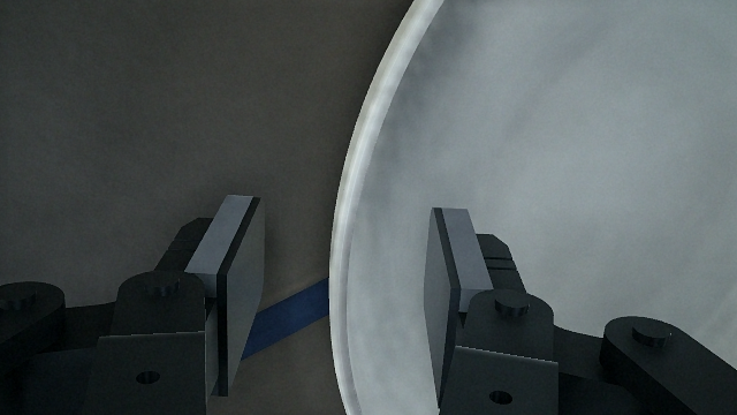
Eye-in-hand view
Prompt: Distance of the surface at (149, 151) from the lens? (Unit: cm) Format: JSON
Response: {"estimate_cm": 15.9}

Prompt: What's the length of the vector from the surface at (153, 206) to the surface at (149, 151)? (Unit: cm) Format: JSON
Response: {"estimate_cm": 1.2}

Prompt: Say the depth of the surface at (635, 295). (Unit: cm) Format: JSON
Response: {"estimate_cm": 23.7}

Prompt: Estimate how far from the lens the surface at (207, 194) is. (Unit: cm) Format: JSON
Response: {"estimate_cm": 16.8}

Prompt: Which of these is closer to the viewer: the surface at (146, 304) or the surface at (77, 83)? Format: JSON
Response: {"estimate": "surface at (146, 304)"}

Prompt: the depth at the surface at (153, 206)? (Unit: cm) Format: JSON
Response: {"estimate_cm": 16.4}

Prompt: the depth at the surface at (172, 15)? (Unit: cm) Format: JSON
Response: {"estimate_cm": 15.1}

